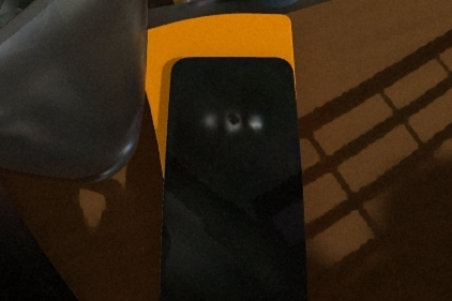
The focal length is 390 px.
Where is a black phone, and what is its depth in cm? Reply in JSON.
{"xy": [252, 225], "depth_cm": 18.4}
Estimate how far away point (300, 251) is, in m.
0.18
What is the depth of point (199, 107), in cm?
21.2
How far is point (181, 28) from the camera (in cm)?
24.7
